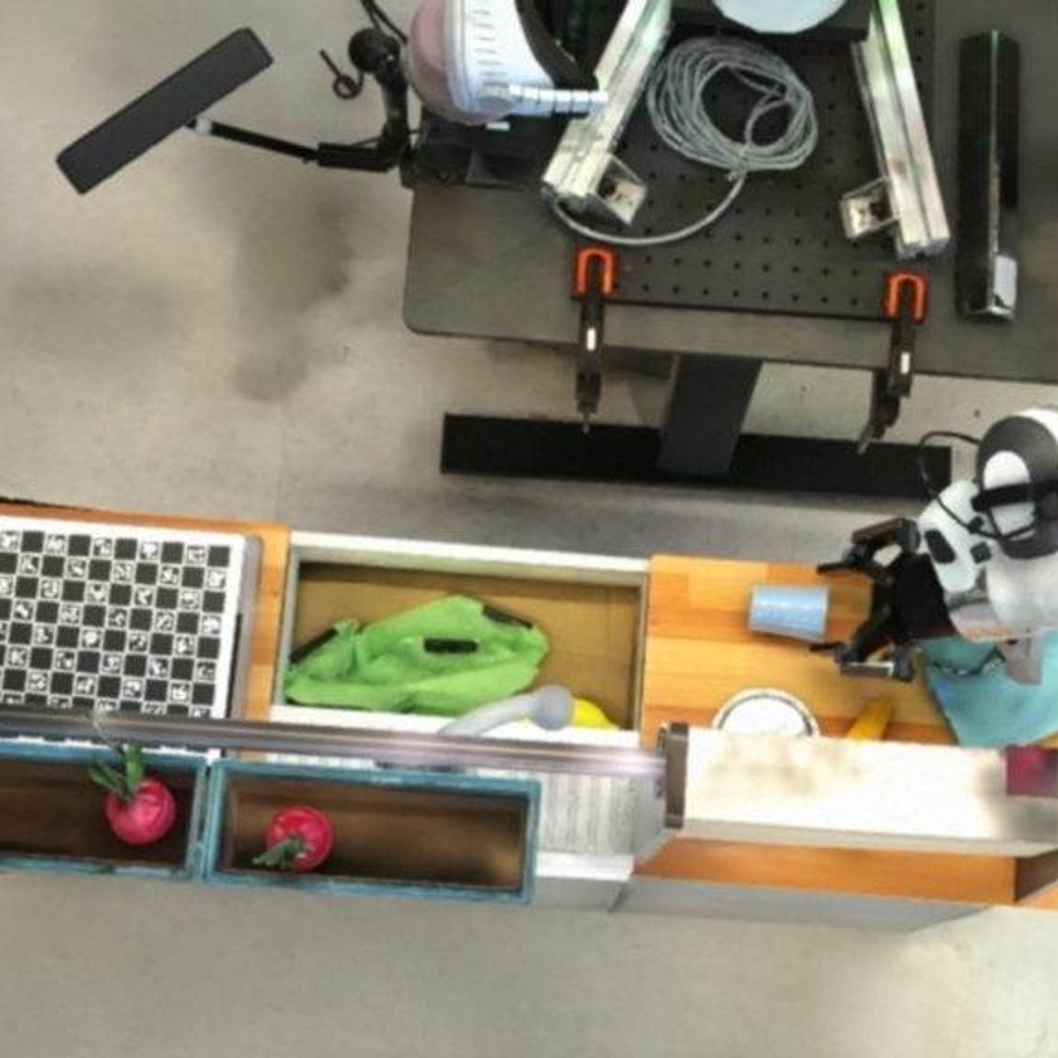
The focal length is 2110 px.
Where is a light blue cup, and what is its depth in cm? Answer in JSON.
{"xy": [765, 612], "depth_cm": 185.6}
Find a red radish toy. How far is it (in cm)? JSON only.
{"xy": [300, 825], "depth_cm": 166.1}
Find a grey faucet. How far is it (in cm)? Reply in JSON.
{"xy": [555, 708], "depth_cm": 170.0}
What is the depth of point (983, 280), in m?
1.798
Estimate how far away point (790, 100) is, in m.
1.826
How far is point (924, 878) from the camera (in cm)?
184.8
